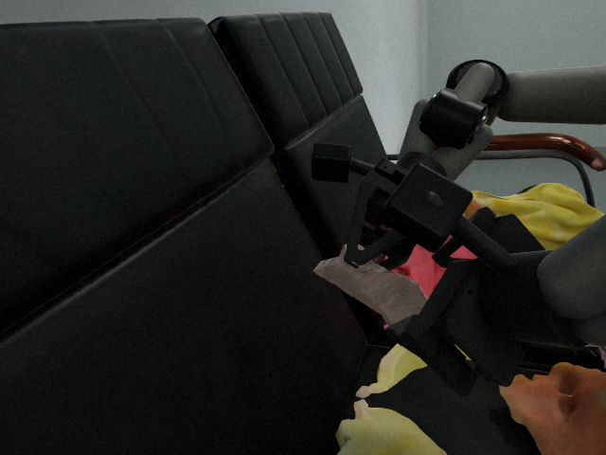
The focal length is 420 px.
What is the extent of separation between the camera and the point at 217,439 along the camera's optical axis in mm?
405

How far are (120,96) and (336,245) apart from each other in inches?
16.39

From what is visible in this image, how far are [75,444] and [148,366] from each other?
0.256 ft

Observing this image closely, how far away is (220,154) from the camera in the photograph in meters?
0.51

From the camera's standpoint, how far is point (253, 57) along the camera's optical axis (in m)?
0.64

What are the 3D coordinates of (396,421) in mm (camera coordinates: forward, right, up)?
(553, 122, -253)

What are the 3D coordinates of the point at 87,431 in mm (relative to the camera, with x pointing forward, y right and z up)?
(311, -159, -150)

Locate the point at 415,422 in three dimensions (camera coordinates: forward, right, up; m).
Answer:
(0.558, 0.148, -0.257)

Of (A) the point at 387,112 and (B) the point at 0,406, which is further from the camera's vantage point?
(A) the point at 387,112

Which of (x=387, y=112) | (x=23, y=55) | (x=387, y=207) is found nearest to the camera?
(x=387, y=207)

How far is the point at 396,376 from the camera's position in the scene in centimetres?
63.2

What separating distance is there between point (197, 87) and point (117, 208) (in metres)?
0.21

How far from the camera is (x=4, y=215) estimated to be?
296 mm

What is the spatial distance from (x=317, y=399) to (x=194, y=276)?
0.804 ft

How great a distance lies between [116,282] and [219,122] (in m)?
0.25

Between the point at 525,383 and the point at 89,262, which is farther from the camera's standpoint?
the point at 525,383

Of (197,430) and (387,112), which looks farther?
(387,112)

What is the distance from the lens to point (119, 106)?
1.343ft

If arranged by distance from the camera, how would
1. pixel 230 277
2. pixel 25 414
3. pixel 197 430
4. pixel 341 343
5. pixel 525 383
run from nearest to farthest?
pixel 25 414 < pixel 197 430 < pixel 230 277 < pixel 525 383 < pixel 341 343

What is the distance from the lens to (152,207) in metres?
0.40

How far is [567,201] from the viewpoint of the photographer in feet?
2.53

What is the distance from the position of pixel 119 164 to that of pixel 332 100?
55.6cm

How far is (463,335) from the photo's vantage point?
0.870 ft
